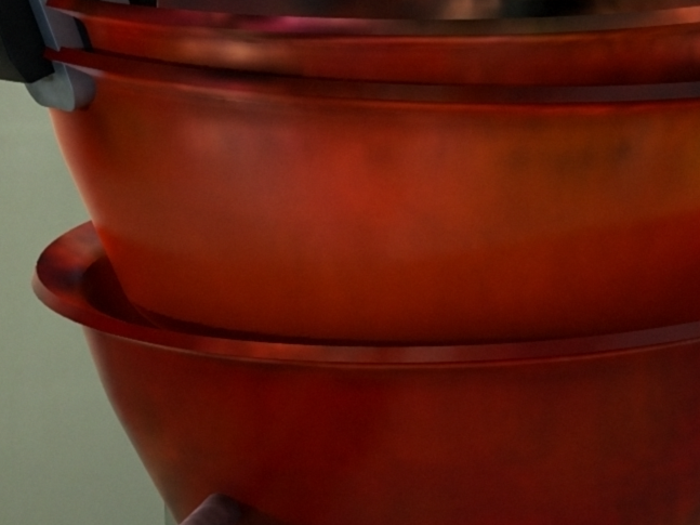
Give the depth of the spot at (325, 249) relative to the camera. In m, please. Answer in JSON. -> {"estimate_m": 0.742}
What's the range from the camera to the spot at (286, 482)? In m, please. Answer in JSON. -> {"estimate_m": 0.761}
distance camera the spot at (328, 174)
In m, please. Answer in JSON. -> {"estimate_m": 0.734}
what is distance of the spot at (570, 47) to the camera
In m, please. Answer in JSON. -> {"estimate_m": 0.727}
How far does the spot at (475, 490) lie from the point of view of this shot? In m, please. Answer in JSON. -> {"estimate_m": 0.753}
